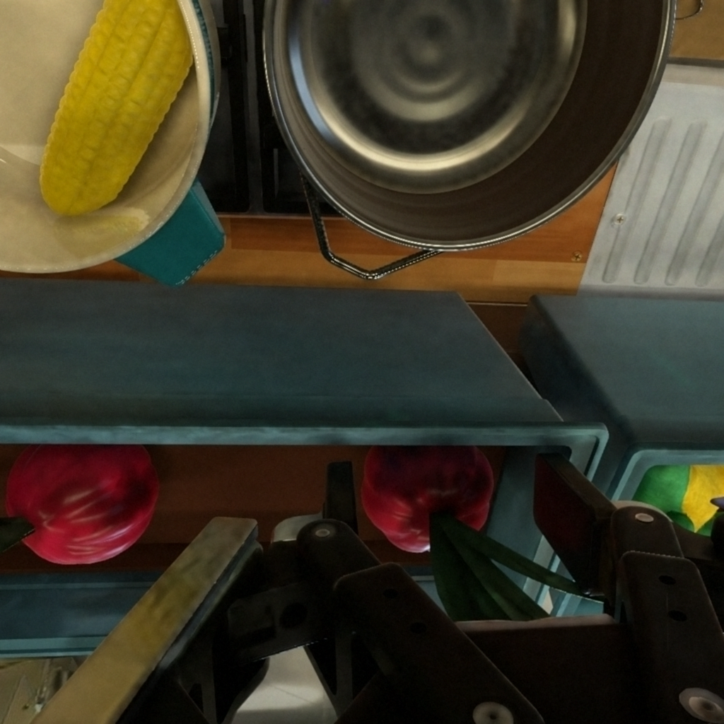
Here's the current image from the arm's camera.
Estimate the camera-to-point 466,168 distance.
approx. 24.9 centimeters

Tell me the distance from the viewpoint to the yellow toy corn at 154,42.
approx. 18.9 centimeters

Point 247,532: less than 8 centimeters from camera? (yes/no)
no

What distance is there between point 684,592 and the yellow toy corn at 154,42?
approx. 20.5 centimeters

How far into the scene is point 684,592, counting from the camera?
approx. 9.2 centimeters

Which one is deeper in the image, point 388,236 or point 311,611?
point 388,236

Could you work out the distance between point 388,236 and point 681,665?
approx. 15.3 centimeters

